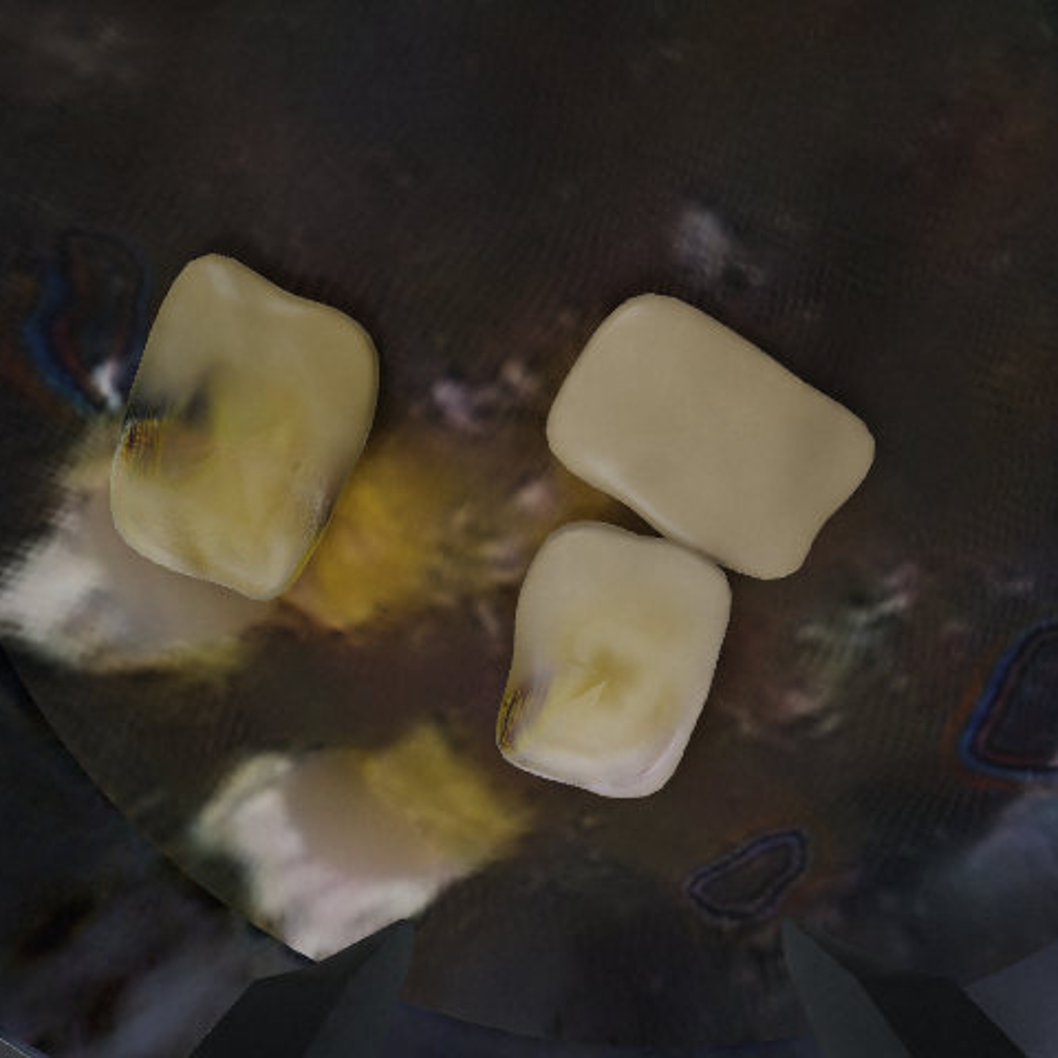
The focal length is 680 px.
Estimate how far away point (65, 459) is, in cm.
16.1
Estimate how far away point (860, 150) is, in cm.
15.3
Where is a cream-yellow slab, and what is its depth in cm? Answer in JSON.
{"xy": [591, 631], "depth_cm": 17.1}
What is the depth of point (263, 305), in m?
0.15
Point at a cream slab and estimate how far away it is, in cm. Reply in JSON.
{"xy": [622, 422], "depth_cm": 15.7}
